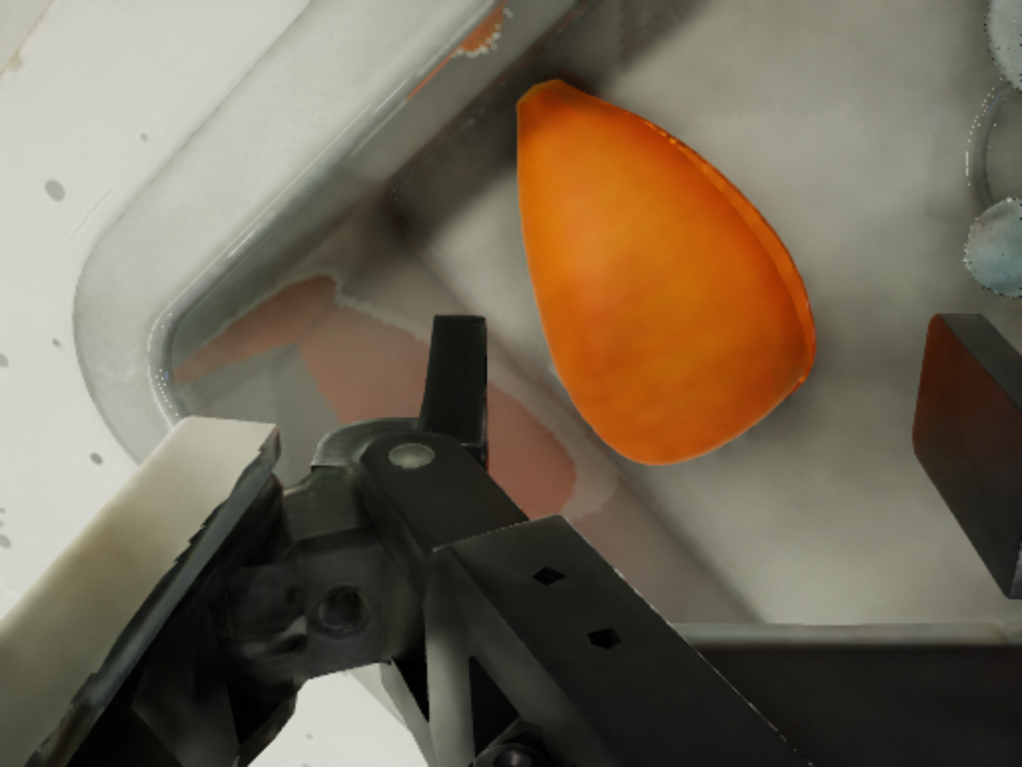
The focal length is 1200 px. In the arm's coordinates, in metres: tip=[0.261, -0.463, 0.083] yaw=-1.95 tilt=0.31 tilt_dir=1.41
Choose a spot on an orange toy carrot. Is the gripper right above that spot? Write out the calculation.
Orange toy carrot: pixel (709, 292)
Going straight down, the gripper lands at: (740, 241)
Gap right in the image: about -0.003 m
Gap up in the image: about -0.006 m
Image right, in the arm's axes = (cos(yaw), sin(yaw)) = (cos(-1.95), sin(-1.95)) = (-0.370, -0.929)
Image up, in the arm's axes = (-sin(yaw), cos(yaw)) = (0.929, -0.370)
Move = gap right * image right + gap up * image up = -0.003 * (-0.370, -0.929) + (-0.006) * (0.929, -0.370) = (-0.004, 0.005) m
Goal = tip + move = (0.261, -0.463) + (-0.004, 0.005) = (0.257, -0.458) m
Length of the move = sqrt((-0.004)^2 + 0.005^2) = 0.006 m
Lined up (within 0.02 m)? 0.006 < 0.02, so yes
